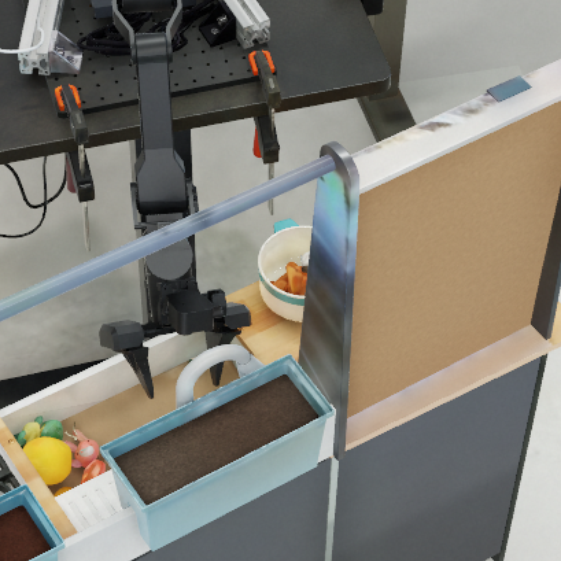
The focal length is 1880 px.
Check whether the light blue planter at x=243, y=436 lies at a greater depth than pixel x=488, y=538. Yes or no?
No.

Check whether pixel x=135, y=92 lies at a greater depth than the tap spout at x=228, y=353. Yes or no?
Yes.

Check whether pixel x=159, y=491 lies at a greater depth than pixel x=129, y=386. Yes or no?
No.

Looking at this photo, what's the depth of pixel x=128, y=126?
2.52m.

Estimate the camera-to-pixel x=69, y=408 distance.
2.46m.

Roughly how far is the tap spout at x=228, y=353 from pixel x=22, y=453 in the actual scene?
0.33m.

